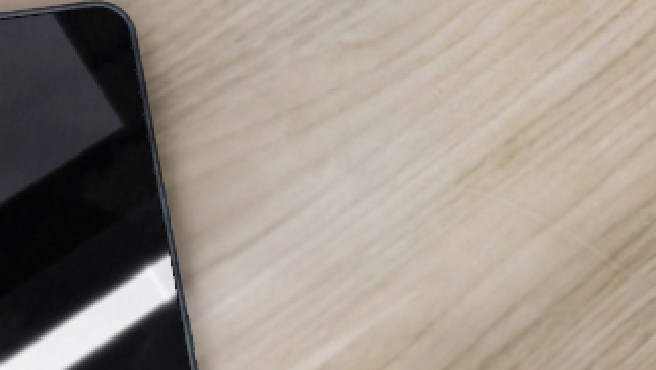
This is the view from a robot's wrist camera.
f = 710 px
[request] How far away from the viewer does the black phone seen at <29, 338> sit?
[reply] 20.7 cm
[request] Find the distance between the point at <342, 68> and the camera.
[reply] 26.2 cm
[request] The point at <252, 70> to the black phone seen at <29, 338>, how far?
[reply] 11.7 cm
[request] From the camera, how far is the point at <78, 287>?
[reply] 21.3 cm
